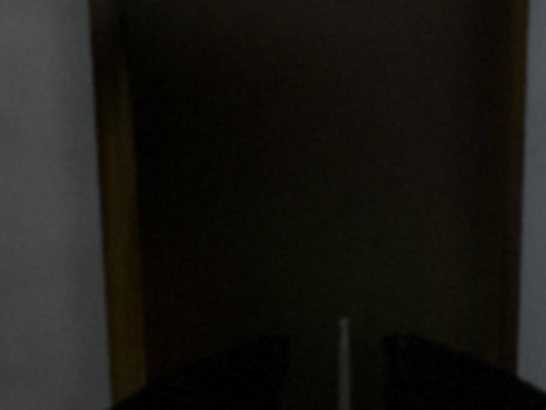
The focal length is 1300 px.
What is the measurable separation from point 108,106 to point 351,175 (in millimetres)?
44

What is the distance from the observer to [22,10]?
0.711ft

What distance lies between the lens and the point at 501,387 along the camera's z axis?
18.0 cm

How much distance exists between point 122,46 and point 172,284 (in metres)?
0.042

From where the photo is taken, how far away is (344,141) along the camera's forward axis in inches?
8.42

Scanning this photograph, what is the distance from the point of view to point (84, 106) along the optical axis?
0.220m

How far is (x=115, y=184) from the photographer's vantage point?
19.6cm

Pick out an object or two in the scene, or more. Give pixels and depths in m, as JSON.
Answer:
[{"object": "thin grey rod", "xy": [346, 392], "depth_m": 0.222}]

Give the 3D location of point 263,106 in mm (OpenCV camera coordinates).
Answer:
(-2, -16, 213)

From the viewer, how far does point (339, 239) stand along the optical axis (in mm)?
218

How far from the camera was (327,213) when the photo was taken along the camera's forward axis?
21.7 centimetres

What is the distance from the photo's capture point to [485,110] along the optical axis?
21.2 centimetres

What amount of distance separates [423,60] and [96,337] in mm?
75

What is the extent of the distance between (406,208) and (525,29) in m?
0.041

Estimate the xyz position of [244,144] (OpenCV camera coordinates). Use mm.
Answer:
(-5, -10, 215)
